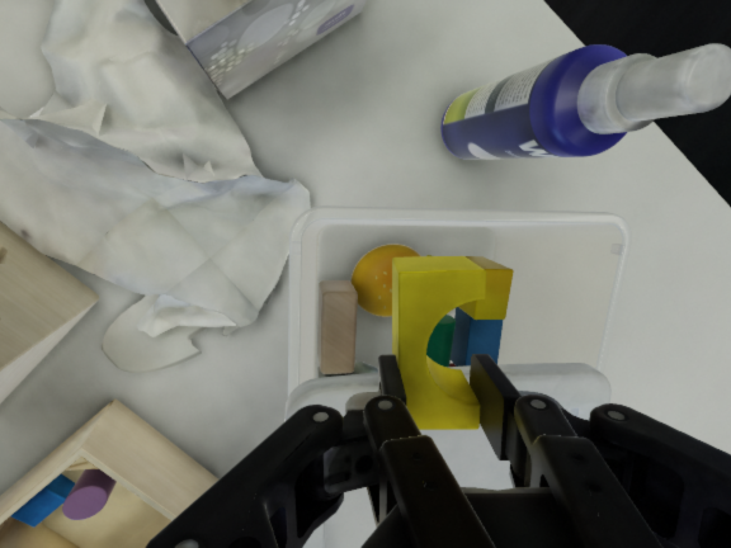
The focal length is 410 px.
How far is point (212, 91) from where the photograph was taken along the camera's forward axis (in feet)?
0.915

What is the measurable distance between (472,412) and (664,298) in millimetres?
358

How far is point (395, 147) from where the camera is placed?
1.049 ft

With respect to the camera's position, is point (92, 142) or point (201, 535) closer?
point (201, 535)

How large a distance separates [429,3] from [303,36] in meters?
0.106

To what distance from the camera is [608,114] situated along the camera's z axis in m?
0.176

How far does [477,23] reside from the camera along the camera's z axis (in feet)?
1.013

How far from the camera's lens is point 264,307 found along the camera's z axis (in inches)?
13.03

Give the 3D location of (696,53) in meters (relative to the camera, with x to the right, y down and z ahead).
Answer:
(0.111, -0.074, 0.143)

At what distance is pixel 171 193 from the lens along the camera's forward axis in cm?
26.8

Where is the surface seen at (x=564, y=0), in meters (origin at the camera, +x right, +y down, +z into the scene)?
(0.496, -0.688, 1.053)

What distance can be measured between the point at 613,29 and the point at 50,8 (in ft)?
4.208

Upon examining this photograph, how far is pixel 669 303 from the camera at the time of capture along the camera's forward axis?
410mm

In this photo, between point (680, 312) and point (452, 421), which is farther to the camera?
point (680, 312)

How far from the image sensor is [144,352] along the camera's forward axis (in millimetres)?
319

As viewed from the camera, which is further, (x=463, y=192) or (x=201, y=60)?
(x=463, y=192)

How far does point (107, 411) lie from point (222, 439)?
95 millimetres
